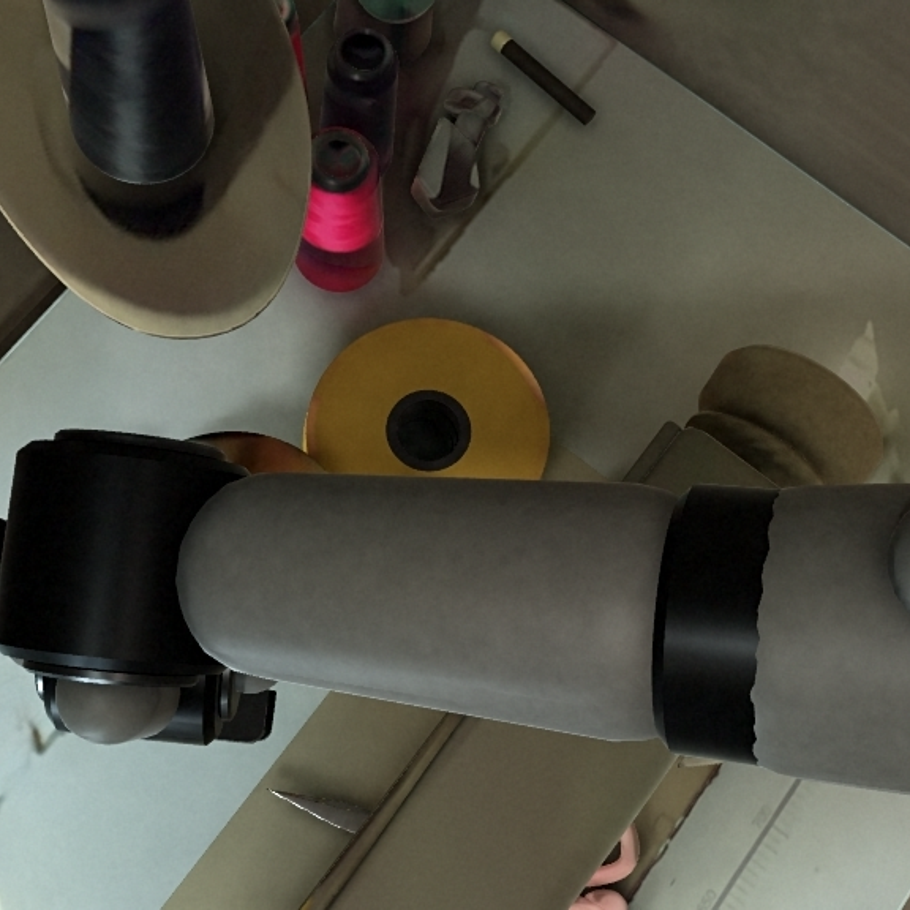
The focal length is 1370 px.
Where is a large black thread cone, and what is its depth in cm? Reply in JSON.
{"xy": [111, 63], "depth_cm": 41.9}
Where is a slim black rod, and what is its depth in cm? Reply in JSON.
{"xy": [586, 114], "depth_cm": 77.5}
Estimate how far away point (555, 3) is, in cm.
80.3
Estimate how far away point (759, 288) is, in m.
0.768
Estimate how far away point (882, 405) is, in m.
0.757
